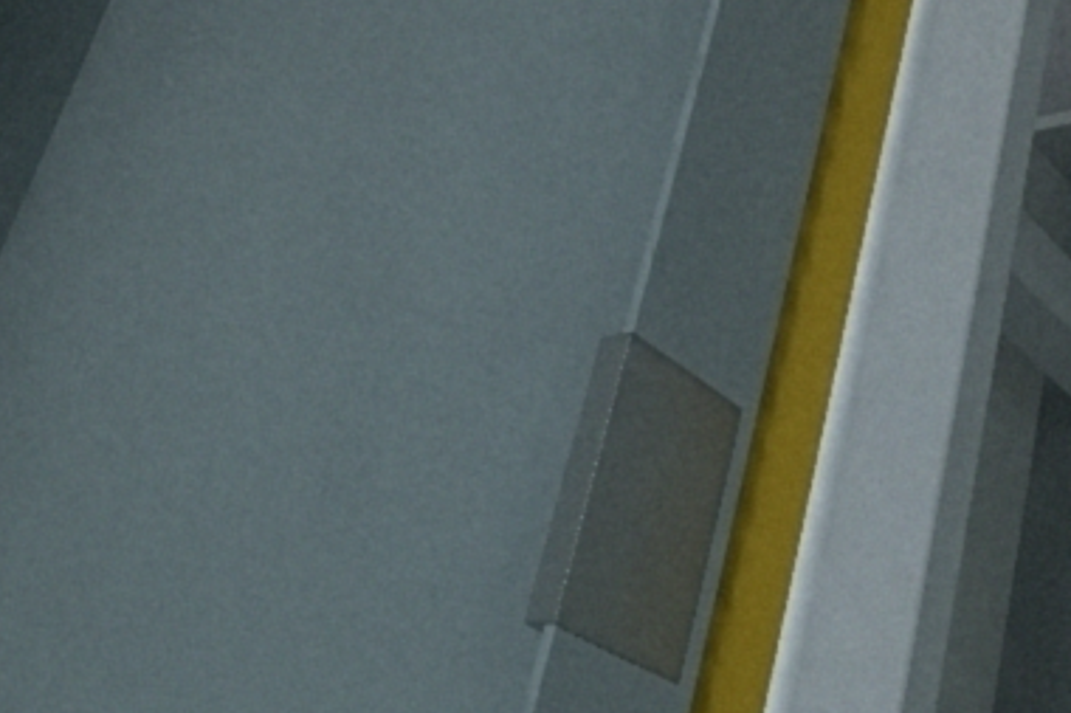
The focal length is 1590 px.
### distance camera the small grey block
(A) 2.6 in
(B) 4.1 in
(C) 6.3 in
C

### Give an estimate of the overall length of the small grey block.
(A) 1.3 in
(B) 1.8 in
A

